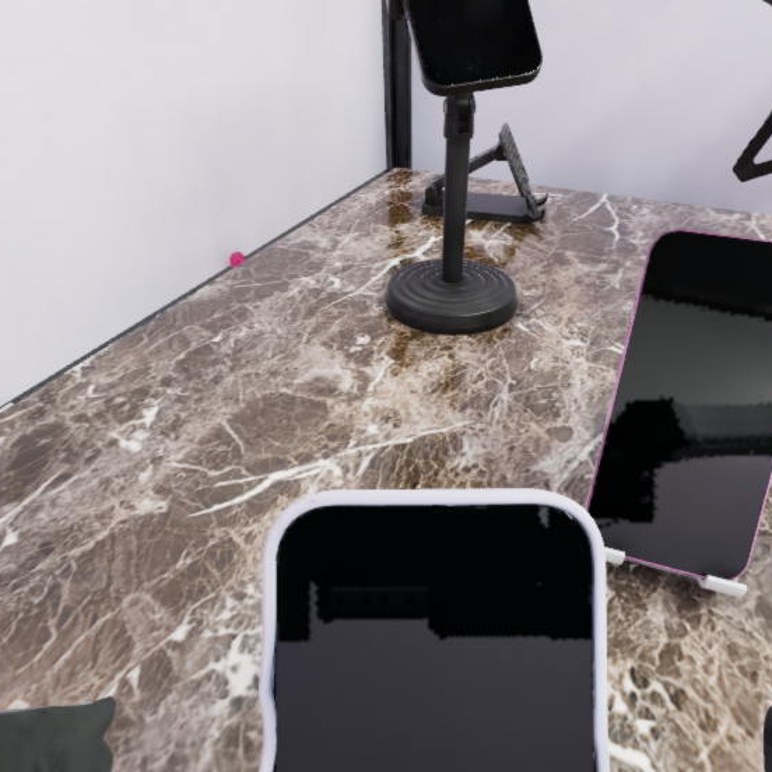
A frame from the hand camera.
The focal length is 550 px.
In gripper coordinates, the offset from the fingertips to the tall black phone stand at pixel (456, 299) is 0.6 inches right, 6.5 inches up and 14.0 inches forward.
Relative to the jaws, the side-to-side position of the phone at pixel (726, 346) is 4.9 inches right.
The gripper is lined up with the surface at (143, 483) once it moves 6.4 inches left and 1.1 inches up.
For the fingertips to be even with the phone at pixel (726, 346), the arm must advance 6.3 inches.
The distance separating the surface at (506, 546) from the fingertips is 2.0 inches.
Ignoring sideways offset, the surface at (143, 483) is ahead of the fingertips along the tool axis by 8.9 inches.
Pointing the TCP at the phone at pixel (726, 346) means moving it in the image up.
